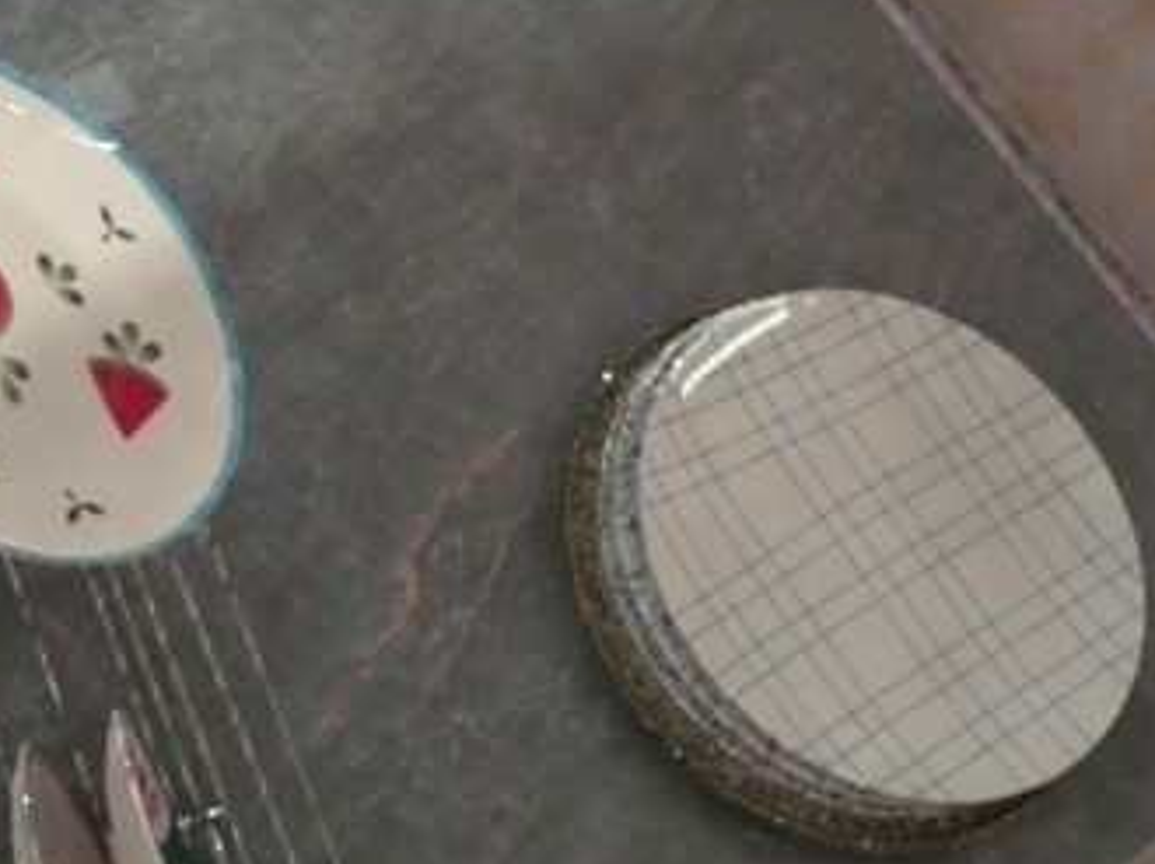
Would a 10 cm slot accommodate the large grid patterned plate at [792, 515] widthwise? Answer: No.
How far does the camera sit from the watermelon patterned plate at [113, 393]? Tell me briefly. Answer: I'd estimate 72.9 cm.
